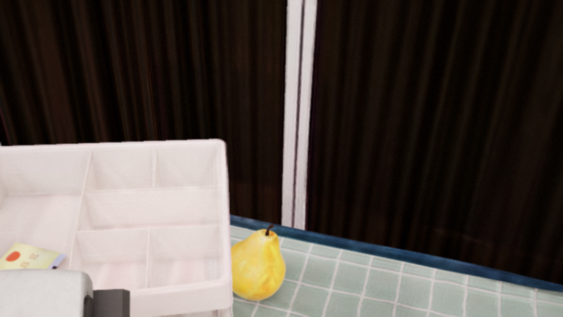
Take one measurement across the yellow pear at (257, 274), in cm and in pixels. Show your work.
Real size ≈ 7.6 cm
Edges: (248, 237), (264, 299)
Size in the image = √((264 - 248)² + (299 - 237)²) = 64 px
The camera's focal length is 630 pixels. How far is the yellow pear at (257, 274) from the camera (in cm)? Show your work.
Distance from the camera = focal length · real size / size in the image = 630 · 7.6 / 64 = 74.8 cm
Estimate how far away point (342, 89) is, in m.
0.874
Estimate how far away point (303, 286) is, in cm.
76.5
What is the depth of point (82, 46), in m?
0.923
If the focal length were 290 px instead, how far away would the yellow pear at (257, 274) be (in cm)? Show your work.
Distance from the camera = focal length · real size / size in the image = 290 · 7.6 / 64 = 34.4 cm
